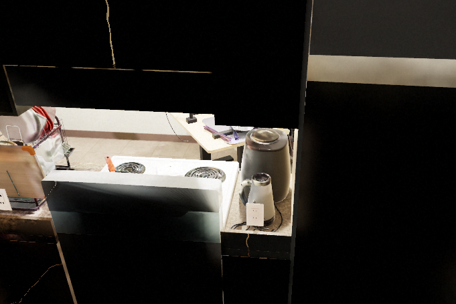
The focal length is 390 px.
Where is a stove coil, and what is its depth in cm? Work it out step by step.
Position in the image: (205, 171)
Opposite edges: (193, 172), (219, 174)
Size in the image = √((219 − 193)² + (174 − 172)²) = 26 px
Actual size ≈ 15.0 cm
Depth = focal length × actual size ÷ size in the image = 390 × 15.0 ÷ 26 = 225.0 cm
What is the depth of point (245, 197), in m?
1.887
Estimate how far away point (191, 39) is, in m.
1.304
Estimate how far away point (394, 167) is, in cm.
147.9
